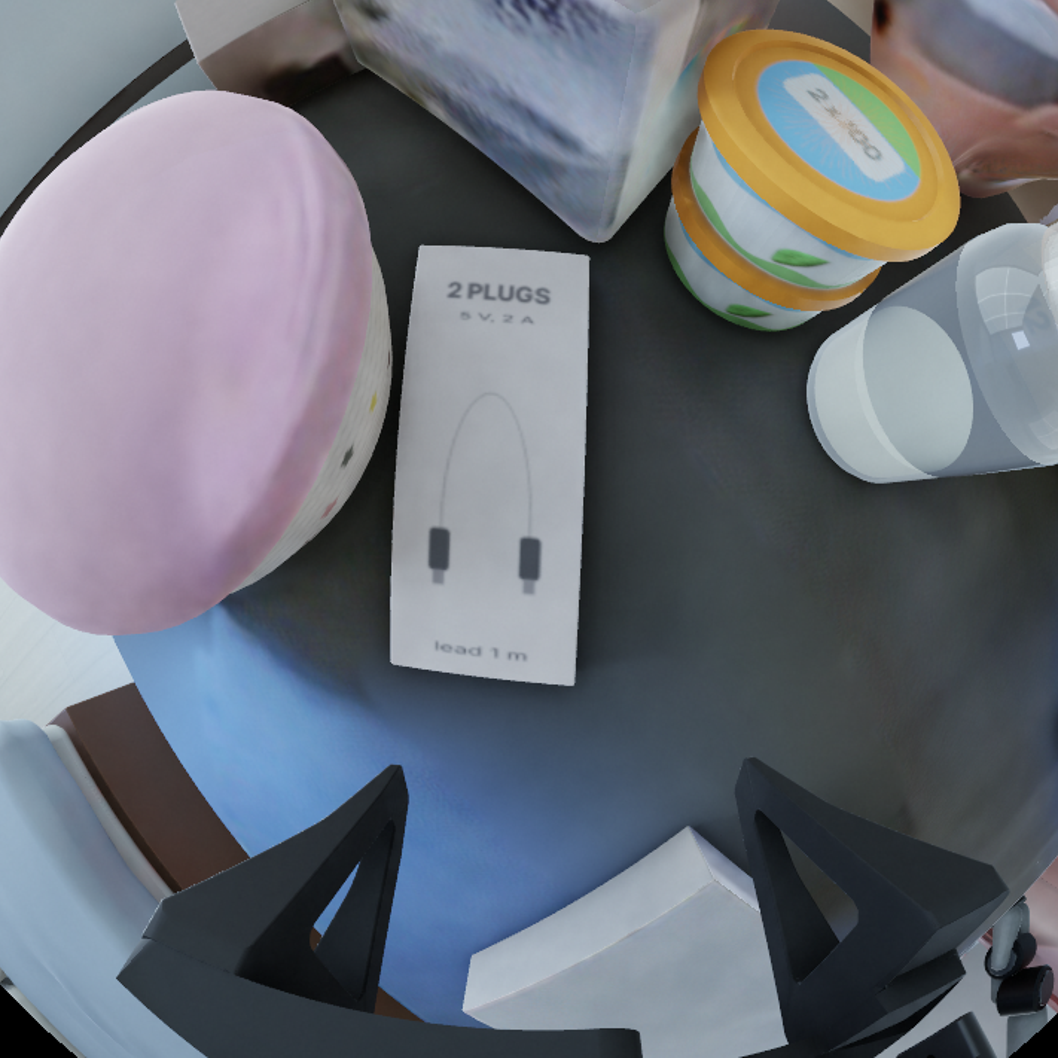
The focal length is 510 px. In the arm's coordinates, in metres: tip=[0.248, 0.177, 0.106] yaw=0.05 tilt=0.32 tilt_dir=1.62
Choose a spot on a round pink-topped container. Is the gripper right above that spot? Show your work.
Round pink-topped container: at (229, 398)
Going straight down, the gripper lands at: (561, 676)
Error right in the picture ~ -0.083 m
Error up in the picture ~ 0.098 m
Picture right, in the arm's axes = (cos(yaw), sin(yaw)) = (cos(0.05), sin(0.05)) = (0.999, 0.050)
Picture up, in the arm's axes = (-sin(yaw), cos(yaw)) = (-0.050, 0.999)
Move = error right * picture right + error up * picture up = -0.083 * (0.999, 0.050) + 0.098 * (-0.050, 0.999) = (-0.088, 0.094) m
Target = tip + move = (0.248, 0.177) + (-0.088, 0.094) = (0.160, 0.271) m
Distance to move = sqrt((-0.088)**2 + 0.094**2) = 0.129 m
Lined up (within 0.02 m)? 0.129 >= 0.02, so no
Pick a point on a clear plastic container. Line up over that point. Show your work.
Clear plastic container: at (967, 329)
Going straight down, the gripper lands at: (561, 676)
Error right in the picture ~ 0.115 m
Error up in the picture ~ 0.122 m
Picture right, in the arm's axes = (cos(yaw), sin(yaw)) = (cos(0.05), sin(0.05)) = (0.999, 0.050)
Picture up, in the arm's axes = (-sin(yaw), cos(yaw)) = (-0.050, 0.999)
Move = error right * picture right + error up * picture up = 0.115 * (0.999, 0.050) + 0.122 * (-0.050, 0.999) = (0.109, 0.128) m
Target = tip + move = (0.248, 0.177) + (0.109, 0.128) = (0.357, 0.305) m
Distance to move = sqrt(0.109**2 + 0.128**2) = 0.168 m
Lined up before the move (within 0.02 m)? 0.168 >= 0.02, so no
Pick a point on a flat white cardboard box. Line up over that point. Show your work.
Flat white cardboard box: at (462, 603)
Going straight down, the gripper lands at: (561, 676)
Error right in the picture ~ -0.040 m
Error up in the picture ~ 0.037 m
Picture right, in the arm's axes = (cos(yaw), sin(yaw)) = (cos(0.05), sin(0.05)) = (0.999, 0.050)
Picture up, in the arm's axes = (-sin(yaw), cos(yaw)) = (-0.050, 0.999)
Move = error right * picture right + error up * picture up = -0.040 * (0.999, 0.050) + 0.037 * (-0.050, 0.999) = (-0.042, 0.035) m
Target = tip + move = (0.248, 0.177) + (-0.042, 0.035) = (0.206, 0.212) m
Distance to move = sqrt((-0.042)**2 + 0.035**2) = 0.055 m
Lined up before the move (within 0.02 m)? 0.055 >= 0.02, so no
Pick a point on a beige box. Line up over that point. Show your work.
Beige box: at (246, 9)
Going straight down, the gripper lands at: (561, 676)
Error right in the picture ~ -0.181 m
Error up in the picture ~ 0.359 m
Picture right, in the arm's axes = (cos(yaw), sin(yaw)) = (cos(0.05), sin(0.05)) = (0.999, 0.050)
Picture up, in the arm's axes = (-sin(yaw), cos(yaw)) = (-0.050, 0.999)
Move = error right * picture right + error up * picture up = -0.181 * (0.999, 0.050) + 0.359 * (-0.050, 0.999) = (-0.199, 0.350) m
Target = tip + move = (0.248, 0.177) + (-0.199, 0.350) = (0.049, 0.527) m
Distance to move = sqrt((-0.199)**2 + 0.350**2) = 0.403 m
Lined up before the move (within 0.02 m)? 0.403 >= 0.02, so no
